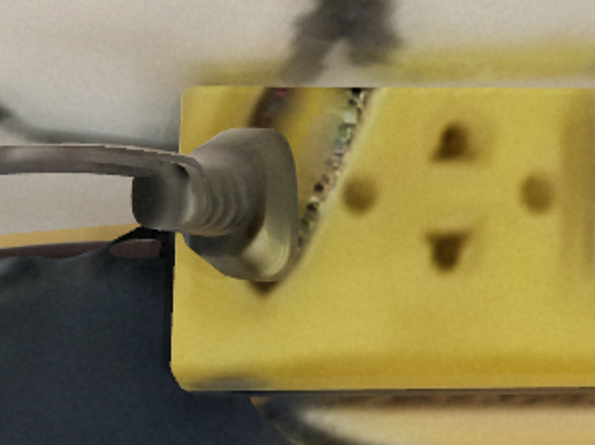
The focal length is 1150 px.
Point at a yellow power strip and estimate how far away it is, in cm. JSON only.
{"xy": [389, 247], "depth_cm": 22.2}
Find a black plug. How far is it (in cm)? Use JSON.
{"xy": [245, 220], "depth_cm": 18.1}
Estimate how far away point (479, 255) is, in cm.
22.3
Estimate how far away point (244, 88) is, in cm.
23.1
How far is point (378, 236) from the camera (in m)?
0.22
